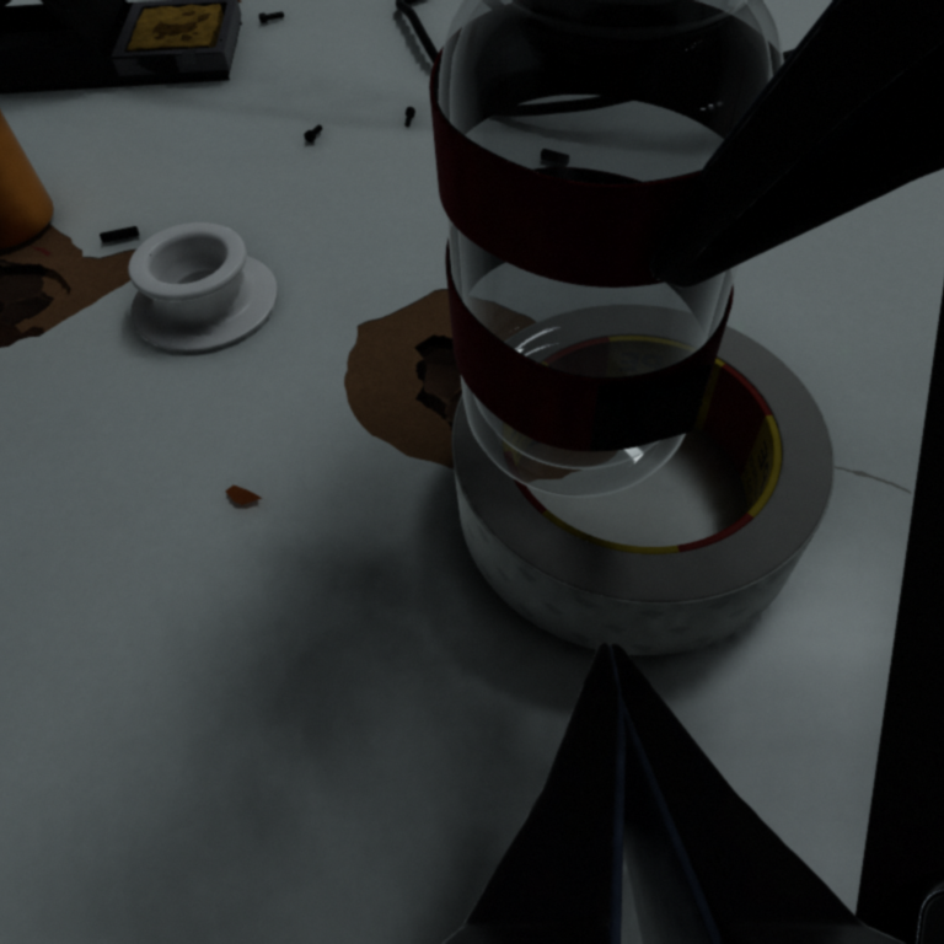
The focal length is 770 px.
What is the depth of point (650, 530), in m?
0.255
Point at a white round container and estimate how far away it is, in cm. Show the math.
Pixel: (188, 261)
Opposite edges: (137, 290), (276, 282)
Size in pixels = √((276 - 137)² + (290 - 282)²) = 139 px
True size ≈ 5.4 cm
Depth = focal length · true size / size in pixels = 770 · 5.4 / 139 = 29.9 cm
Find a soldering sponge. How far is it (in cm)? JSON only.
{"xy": [165, 37], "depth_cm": 42.3}
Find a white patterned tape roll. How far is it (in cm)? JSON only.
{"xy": [759, 409], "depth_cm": 24.1}
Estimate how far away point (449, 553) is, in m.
0.250
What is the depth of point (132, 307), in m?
0.315
